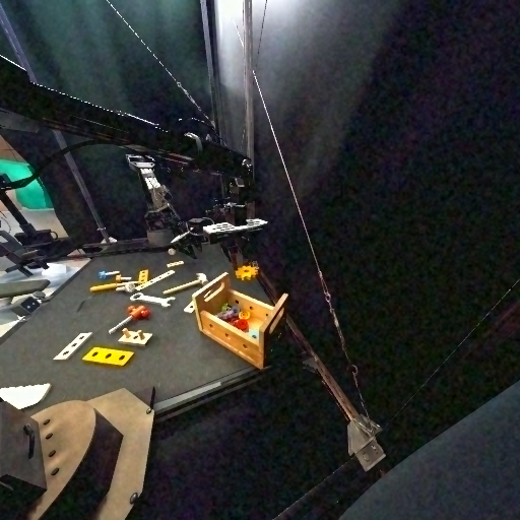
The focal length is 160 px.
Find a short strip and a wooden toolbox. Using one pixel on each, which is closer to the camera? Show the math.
Short strip: at (76, 341), depth: about 41.4 cm
Wooden toolbox: at (246, 343), depth: about 35.7 cm
Comparison: 35.7 < 41.4
Closer: wooden toolbox
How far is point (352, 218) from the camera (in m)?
0.24
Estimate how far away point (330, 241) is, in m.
0.28
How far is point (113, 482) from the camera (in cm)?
20.8
